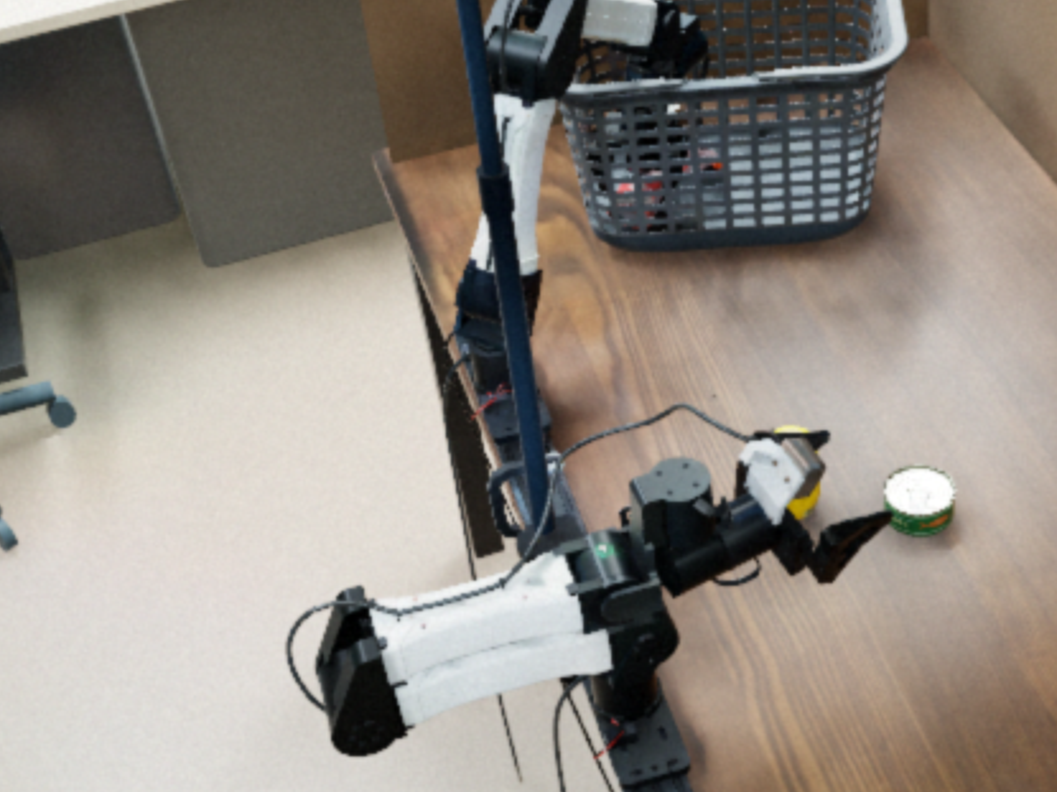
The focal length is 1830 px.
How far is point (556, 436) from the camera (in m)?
2.098
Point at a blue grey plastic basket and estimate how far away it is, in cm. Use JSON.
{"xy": [816, 171], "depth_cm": 220.4}
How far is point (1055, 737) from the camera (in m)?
1.721
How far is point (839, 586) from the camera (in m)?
1.886
